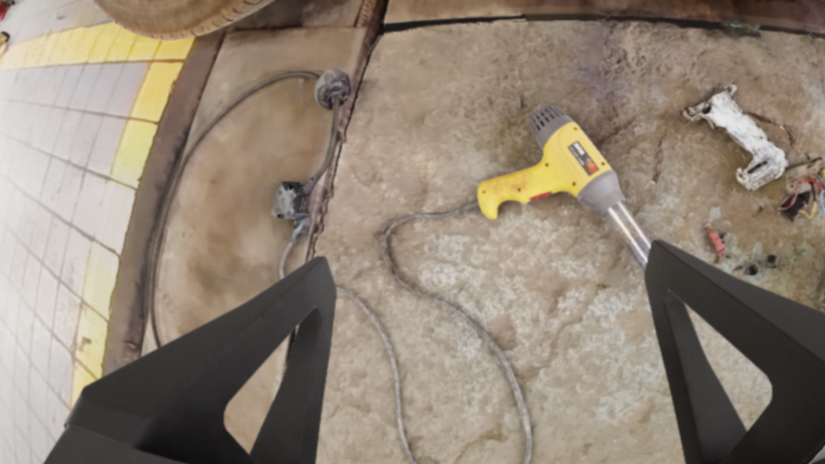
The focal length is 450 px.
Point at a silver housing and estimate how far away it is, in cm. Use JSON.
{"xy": [759, 170], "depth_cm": 52.5}
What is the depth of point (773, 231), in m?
0.50
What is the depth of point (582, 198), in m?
0.54
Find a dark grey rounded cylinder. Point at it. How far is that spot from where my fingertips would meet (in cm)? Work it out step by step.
Where the fingertips would meet: at (490, 268), depth ≈ 12.0 cm
Dark grey rounded cylinder: at (341, 79), depth ≈ 65.5 cm
Ahead = object depth − fingertip depth = 65.5 − 12.0 = 53.5 cm
Right of the fingertips ≈ -21.3 cm
Down from the fingertips ≈ -19.6 cm
Total distance = √(ahead² + right² + down²) = √(53.5² + (-21.3)² + (-19.6)²) = 60.8 cm
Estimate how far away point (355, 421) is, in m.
0.58
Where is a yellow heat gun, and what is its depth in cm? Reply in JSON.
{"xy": [602, 194], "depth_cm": 52.7}
